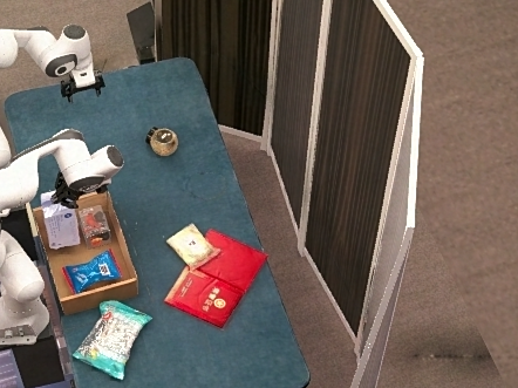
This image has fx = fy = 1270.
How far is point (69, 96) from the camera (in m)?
4.223
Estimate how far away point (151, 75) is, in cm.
458.6
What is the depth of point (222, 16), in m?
4.701
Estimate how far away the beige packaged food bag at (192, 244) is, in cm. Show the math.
Actual size ≈ 14.1 cm
Edges: (180, 231), (207, 261)
Size in the image = √((207 − 180)² + (261 − 231)²) = 40 px
Depth = focal length × actual size / size in the image = 1270 × 14.1 / 40 = 447.7 cm
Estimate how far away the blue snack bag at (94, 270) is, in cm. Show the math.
Actual size ≈ 16.8 cm
Edges: (68, 281), (116, 262)
Size in the image = √((116 − 68)² + (281 − 262)²) = 52 px
Depth = focal length × actual size / size in the image = 1270 × 16.8 / 52 = 410.3 cm
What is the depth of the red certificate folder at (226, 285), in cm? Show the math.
Actual size ≈ 18.2 cm
Edges: (198, 267), (243, 296)
Size in the image = √((243 − 198)² + (296 − 267)²) = 54 px
Depth = focal length × actual size / size in the image = 1270 × 18.2 / 54 = 428.0 cm
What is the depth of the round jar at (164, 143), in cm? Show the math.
Actual size ≈ 9.3 cm
Edges: (164, 128), (164, 155)
Size in the image = 155 − 128 = 27 px
Depth = focal length × actual size / size in the image = 1270 × 9.3 / 27 = 437.4 cm
